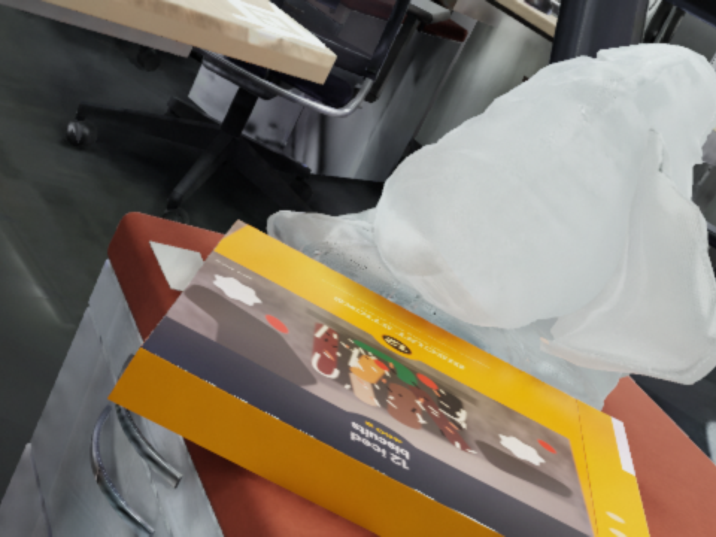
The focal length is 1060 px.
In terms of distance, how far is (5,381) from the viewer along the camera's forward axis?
1578mm

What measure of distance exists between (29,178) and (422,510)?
5.870 feet

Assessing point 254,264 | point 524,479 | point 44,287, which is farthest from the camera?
point 44,287

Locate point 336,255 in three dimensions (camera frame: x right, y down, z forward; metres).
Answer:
(-0.018, -0.011, 0.883)

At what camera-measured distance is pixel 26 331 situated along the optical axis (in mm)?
1719

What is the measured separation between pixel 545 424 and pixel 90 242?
4.851 feet

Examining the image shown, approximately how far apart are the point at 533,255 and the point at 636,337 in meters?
0.115

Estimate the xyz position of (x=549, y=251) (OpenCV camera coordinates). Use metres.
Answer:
(0.156, -0.014, 0.862)

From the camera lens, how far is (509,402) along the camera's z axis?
0.799 meters

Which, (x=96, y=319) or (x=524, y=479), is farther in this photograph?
(x=96, y=319)

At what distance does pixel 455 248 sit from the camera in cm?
81.8

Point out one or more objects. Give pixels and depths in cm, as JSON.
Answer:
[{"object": "cardboard box", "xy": [349, 361], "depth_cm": 72.7}]

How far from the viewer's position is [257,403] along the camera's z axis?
2.048ft

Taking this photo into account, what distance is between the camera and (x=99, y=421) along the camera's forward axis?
803 millimetres

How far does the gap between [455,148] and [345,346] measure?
0.665 ft

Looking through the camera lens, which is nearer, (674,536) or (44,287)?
(674,536)

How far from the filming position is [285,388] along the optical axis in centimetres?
65.4

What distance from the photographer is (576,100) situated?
87.3 cm
